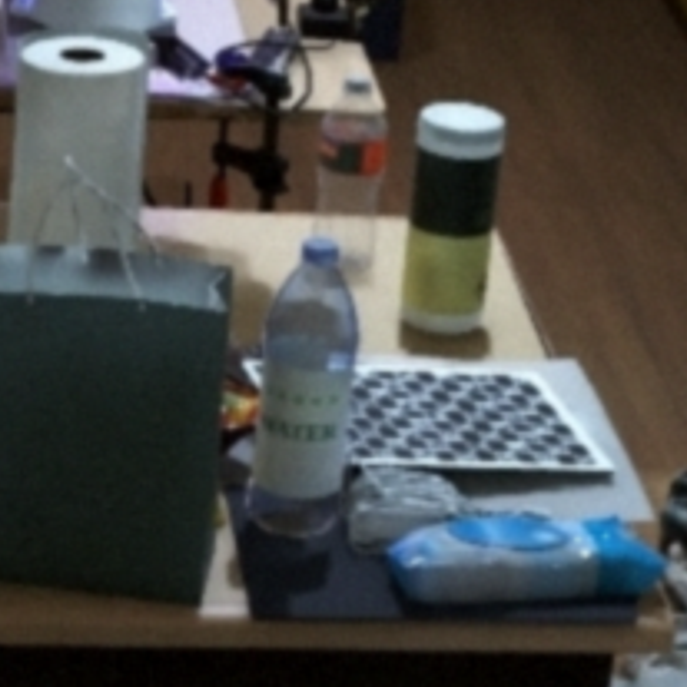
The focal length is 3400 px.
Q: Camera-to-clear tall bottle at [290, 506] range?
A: 291 centimetres
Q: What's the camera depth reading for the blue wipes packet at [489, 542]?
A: 287 centimetres
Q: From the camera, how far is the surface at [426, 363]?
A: 330 centimetres
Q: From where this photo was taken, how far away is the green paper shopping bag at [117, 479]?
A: 277 centimetres
